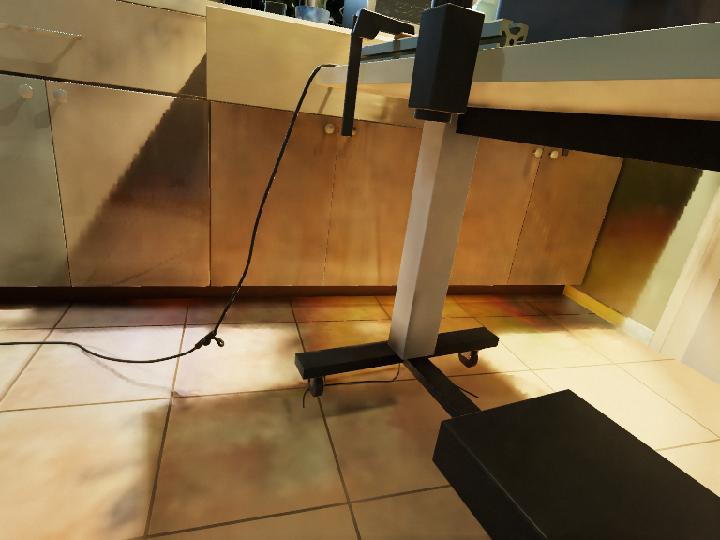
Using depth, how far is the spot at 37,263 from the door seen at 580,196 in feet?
6.4
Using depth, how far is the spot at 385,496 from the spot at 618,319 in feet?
4.6
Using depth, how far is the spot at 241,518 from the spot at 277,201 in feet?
3.0
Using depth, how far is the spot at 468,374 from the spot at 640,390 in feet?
1.8
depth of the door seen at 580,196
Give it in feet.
5.6
